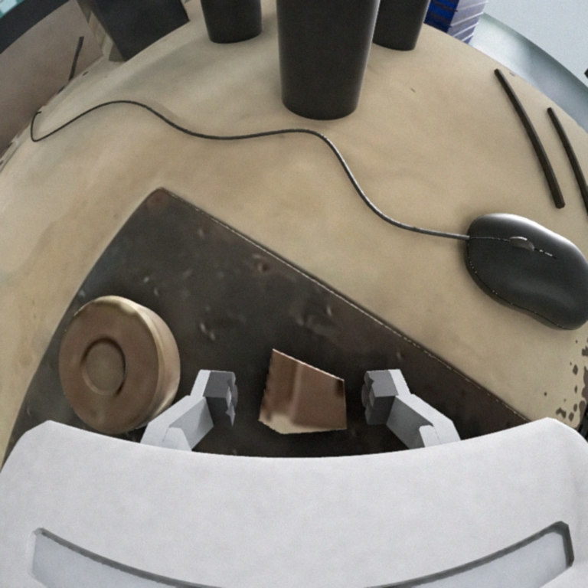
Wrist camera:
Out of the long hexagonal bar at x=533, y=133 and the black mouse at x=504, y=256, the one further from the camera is the long hexagonal bar.
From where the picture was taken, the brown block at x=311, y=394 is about 119 millimetres away.
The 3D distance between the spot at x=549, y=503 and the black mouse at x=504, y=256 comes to 130 millimetres.
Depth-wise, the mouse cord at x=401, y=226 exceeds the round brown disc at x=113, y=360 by 40 millimetres.
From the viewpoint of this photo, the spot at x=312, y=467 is 68 millimetres away.
